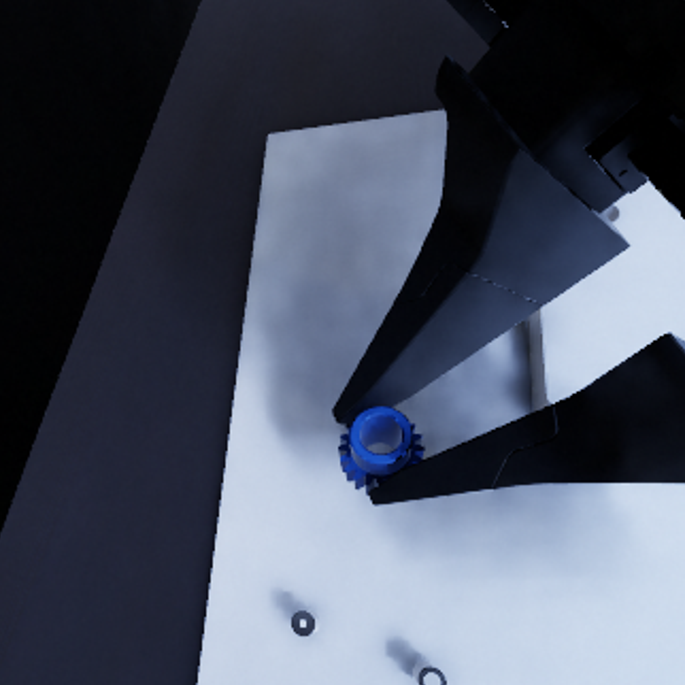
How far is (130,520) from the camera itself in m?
0.18

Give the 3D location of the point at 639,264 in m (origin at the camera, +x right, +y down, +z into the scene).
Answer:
(0.092, -0.019, 0.207)

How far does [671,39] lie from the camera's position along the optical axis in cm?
10.8

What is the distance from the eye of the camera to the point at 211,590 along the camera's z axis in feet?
0.53

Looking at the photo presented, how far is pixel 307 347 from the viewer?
0.694ft

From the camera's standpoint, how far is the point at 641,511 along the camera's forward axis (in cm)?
17.7

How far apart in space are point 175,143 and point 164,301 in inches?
4.03

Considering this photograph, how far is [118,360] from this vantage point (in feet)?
0.72

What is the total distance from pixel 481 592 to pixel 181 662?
109 mm

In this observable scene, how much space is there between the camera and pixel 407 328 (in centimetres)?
12.0

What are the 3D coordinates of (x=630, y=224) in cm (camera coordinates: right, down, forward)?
(9.2, -3.3, 21.6)

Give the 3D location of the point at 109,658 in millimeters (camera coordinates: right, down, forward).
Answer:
(-91, 123, 152)

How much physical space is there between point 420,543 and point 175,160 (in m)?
0.23

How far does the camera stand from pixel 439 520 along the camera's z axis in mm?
175

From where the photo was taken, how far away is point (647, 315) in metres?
0.20

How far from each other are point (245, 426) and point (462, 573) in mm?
95
